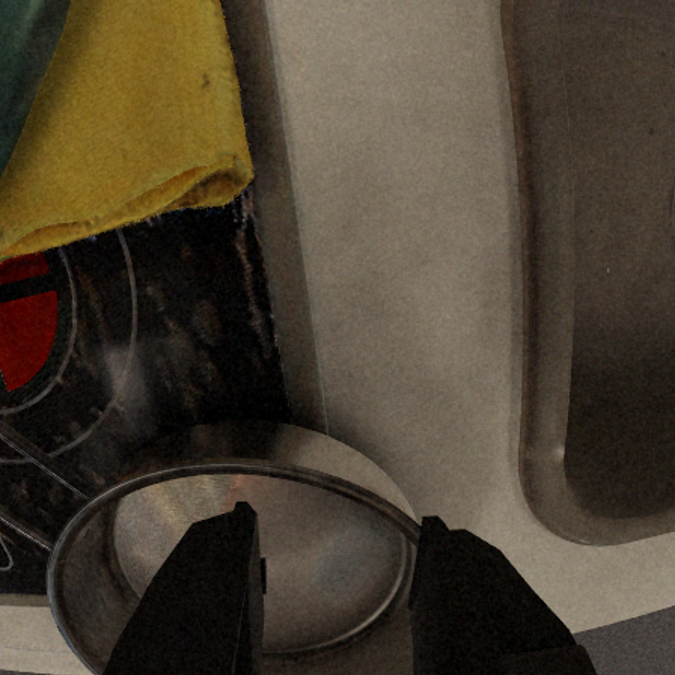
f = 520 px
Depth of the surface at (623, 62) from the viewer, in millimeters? 160
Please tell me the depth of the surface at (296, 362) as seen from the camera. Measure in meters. 0.12
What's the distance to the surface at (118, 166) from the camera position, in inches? 4
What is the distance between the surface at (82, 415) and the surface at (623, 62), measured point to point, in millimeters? 216
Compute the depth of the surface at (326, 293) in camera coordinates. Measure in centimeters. 12
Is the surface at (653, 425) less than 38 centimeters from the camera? Yes.
